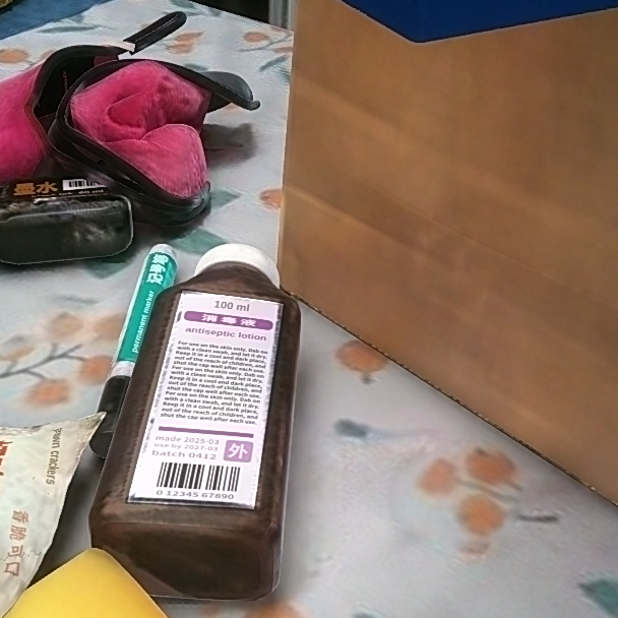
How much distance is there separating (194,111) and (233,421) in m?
0.26

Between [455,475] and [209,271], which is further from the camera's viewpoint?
[209,271]

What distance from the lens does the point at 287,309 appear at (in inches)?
14.20

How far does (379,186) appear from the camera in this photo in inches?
14.45

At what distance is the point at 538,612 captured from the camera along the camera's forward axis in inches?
11.69

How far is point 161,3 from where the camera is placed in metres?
0.77

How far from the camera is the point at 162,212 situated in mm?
464

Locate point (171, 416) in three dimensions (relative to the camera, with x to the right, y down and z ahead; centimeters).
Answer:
(-4.7, 3.7, 30.6)

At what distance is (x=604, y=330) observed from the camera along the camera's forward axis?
31.3cm

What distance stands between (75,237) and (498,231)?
0.695ft

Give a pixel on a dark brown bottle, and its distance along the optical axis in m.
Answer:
[227,366], 0.329 m

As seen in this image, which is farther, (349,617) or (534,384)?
(534,384)

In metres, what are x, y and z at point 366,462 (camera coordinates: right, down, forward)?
(0.022, 0.060, 0.348)

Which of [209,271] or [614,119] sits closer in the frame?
[614,119]

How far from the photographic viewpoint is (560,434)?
1.127 feet

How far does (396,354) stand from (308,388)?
0.04 meters

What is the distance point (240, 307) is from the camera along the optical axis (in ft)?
1.18
